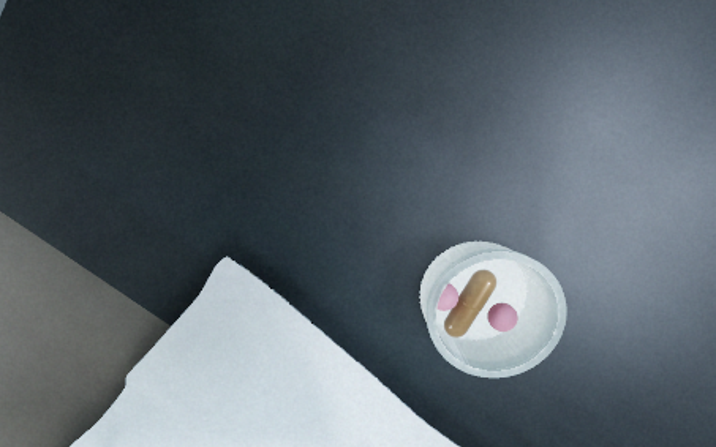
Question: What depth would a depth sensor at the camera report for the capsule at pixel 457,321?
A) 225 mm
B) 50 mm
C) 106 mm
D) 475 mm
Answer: C

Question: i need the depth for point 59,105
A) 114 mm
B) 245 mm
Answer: A

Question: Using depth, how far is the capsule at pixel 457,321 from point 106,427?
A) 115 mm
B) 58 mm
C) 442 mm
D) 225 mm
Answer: A

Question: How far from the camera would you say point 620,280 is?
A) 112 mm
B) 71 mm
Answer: A

